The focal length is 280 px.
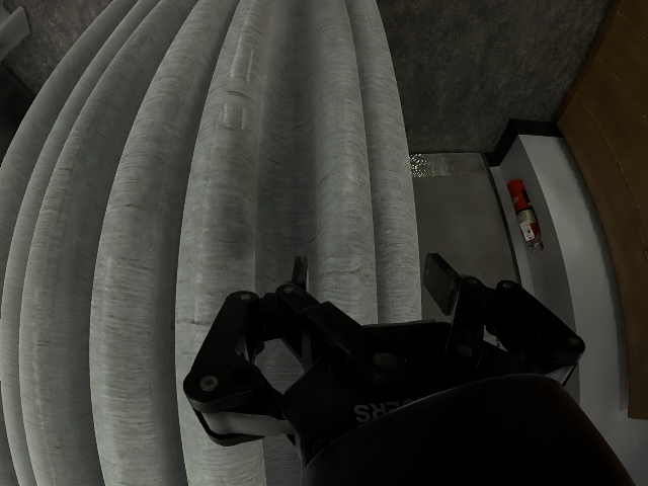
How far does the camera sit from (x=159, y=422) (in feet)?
0.485

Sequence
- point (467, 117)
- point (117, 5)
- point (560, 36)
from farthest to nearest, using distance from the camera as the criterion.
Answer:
point (467, 117), point (560, 36), point (117, 5)

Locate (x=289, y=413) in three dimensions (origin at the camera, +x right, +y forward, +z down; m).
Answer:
(-0.009, 0.065, 0.045)

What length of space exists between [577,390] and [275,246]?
5.984 feet

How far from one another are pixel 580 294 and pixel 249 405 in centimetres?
187.7

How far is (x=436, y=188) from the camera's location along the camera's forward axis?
1942 mm

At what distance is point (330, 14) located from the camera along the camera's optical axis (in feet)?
1.153

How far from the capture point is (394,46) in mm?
1216

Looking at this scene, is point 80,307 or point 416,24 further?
point 416,24

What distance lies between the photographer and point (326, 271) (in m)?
0.205

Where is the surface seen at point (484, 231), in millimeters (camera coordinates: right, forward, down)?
(1126, 1779, -82)

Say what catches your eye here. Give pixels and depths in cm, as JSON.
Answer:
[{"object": "fire extinguisher", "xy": [523, 207], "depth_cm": 153.8}]

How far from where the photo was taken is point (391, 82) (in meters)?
0.348

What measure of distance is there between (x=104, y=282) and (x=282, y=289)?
0.442 ft

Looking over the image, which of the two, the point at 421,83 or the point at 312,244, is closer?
the point at 312,244

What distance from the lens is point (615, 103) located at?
850 mm

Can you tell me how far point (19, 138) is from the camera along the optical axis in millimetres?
291

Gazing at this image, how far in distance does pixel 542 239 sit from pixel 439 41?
1.351 metres
